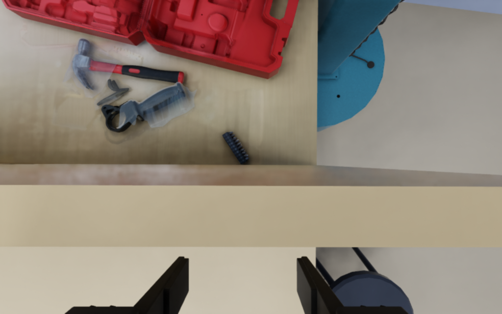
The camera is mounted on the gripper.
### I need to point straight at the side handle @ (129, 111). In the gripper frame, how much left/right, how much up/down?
Left by 23.5 cm; up by 17.2 cm

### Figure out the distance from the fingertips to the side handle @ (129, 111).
Roughly 43.6 cm

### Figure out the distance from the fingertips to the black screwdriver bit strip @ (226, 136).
Roughly 37.2 cm

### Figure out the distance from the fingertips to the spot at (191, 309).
Roughly 44.1 cm

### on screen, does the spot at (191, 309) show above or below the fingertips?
Below

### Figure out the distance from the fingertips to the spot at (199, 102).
Roughly 42.1 cm

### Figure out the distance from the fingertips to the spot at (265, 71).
Roughly 39.7 cm

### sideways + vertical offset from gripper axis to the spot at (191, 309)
Left by 11.8 cm; down by 23.5 cm

